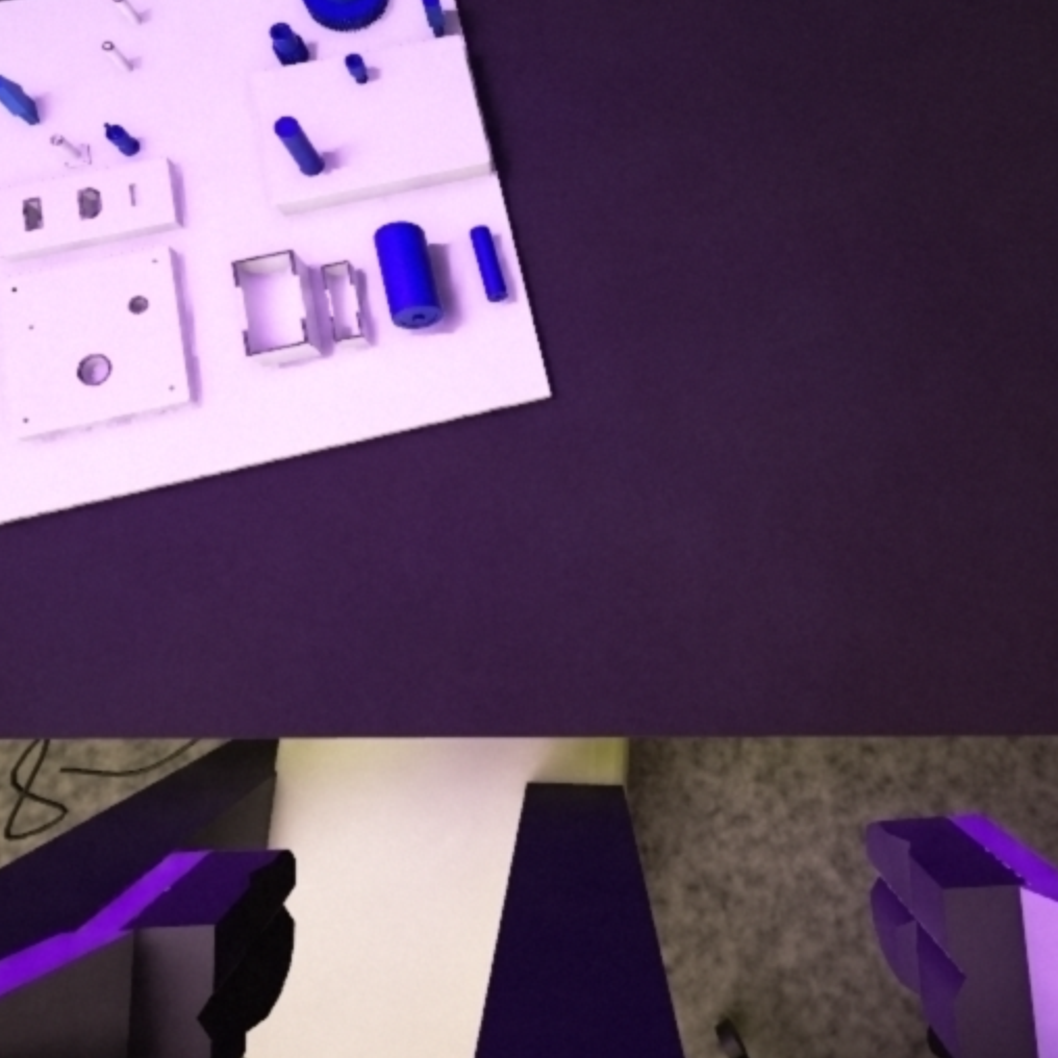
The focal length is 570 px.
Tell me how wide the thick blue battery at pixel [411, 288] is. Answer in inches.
1.2 inches
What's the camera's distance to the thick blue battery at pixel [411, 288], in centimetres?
35.4 centimetres
